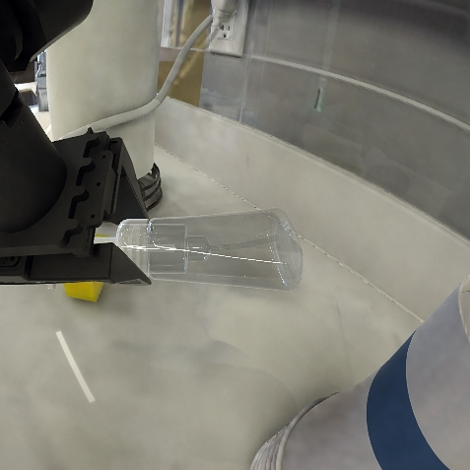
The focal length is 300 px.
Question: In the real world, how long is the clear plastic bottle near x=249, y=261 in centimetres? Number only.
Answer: 10.9

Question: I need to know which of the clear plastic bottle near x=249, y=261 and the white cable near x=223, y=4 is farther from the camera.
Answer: white cable

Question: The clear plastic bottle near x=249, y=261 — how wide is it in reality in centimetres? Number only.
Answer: 5.5

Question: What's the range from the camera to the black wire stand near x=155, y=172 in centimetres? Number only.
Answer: 45.0

